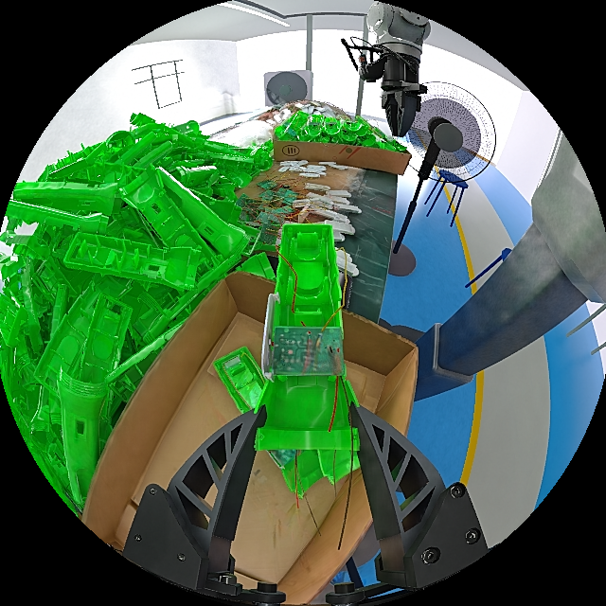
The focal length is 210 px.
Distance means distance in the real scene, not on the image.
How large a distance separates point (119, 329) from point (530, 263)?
0.481m

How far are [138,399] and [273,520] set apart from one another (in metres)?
0.183

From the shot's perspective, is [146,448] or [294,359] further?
[146,448]

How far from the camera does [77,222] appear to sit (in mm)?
129

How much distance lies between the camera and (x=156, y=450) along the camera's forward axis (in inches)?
6.61

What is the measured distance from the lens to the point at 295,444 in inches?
3.95

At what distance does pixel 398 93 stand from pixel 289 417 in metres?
0.455

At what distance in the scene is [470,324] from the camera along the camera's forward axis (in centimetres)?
27.9

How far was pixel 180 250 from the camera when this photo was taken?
0.690 ft

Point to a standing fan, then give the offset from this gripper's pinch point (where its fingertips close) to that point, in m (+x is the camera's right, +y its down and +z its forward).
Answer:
(439,134), offset (0.509, -0.683, 0.407)

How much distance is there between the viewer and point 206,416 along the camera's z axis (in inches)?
7.93

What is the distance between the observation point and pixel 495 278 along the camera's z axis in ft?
0.753

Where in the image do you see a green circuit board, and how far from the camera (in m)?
[293, 358], 0.104 m

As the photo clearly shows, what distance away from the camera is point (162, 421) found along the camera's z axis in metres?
0.173

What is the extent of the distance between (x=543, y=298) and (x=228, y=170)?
0.659 m

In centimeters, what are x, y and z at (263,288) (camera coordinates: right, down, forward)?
(-4.1, -1.5, 21.8)

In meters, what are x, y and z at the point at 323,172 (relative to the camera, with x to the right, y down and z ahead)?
(0.053, -0.339, 0.485)

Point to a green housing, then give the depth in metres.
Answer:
(169, 224), 0.217 metres

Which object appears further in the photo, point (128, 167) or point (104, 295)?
point (128, 167)

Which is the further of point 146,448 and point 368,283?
point 368,283
